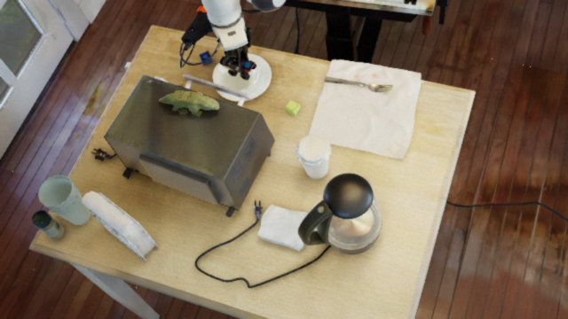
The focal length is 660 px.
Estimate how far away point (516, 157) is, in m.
2.718
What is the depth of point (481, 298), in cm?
246.0
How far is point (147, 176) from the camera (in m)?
1.825
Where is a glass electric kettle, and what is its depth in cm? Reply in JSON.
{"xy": [354, 198], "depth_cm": 149.1}
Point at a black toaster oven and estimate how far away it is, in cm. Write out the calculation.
Position in the image: (209, 143)
Edge pixels: (120, 110), (262, 164)
Apparent size = √((262 - 120)² + (164 - 110)²) = 152 px
Real size ≈ 39.5 cm
Distance from the camera = focal length · real size / apparent size = 660 · 39.5 / 152 = 171.5 cm
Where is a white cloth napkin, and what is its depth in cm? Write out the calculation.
Position in the image: (360, 120)
Edge pixels: (318, 95), (414, 117)
Apparent size = √((414 - 318)² + (117 - 95)²) = 98 px
Real size ≈ 27.8 cm
Distance from the camera = focal length · real size / apparent size = 660 · 27.8 / 98 = 187.2 cm
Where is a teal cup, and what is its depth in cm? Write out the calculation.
Position in the image: (59, 194)
Edge pixels: (43, 204), (69, 179)
Apparent size = √((69 - 43)² + (204 - 179)²) = 36 px
Real size ≈ 9.0 cm
Distance from the camera = focal length · real size / apparent size = 660 · 9.0 / 36 = 165.0 cm
